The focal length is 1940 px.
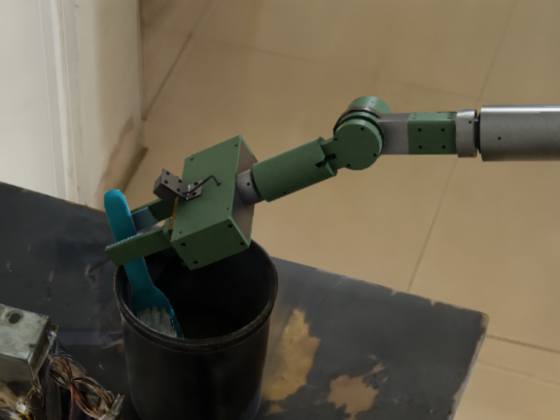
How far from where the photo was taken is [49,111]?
10.434 feet

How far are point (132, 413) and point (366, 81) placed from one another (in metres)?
1.655

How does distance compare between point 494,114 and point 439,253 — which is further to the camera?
point 439,253

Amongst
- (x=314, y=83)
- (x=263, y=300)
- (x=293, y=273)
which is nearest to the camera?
(x=263, y=300)

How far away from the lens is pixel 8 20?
290.5cm

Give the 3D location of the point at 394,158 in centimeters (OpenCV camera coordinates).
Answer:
(21.4, -9.6, 363.3)

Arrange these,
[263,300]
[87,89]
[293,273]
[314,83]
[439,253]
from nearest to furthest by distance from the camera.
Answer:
[263,300]
[293,273]
[87,89]
[439,253]
[314,83]

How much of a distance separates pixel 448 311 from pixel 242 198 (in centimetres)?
43.0

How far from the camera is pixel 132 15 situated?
3.381 m

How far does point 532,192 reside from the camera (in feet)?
11.739

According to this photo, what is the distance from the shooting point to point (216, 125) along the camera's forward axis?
3.686m

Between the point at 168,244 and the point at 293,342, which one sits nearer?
the point at 168,244

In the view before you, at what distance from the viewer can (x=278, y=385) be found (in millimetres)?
2276

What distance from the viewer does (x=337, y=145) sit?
2.007m

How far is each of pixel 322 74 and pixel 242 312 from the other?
1.600 metres

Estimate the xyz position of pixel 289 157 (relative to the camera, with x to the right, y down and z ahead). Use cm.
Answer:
(1.0, -5.5, 201.8)

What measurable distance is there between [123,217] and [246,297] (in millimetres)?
209

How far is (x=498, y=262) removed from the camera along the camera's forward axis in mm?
3449

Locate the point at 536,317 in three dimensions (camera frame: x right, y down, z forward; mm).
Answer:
(444, 186, 3359)

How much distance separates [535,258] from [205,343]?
4.887 feet

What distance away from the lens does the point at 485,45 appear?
3871 mm

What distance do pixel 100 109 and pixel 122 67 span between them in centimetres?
10.9

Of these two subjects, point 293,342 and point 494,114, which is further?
point 293,342
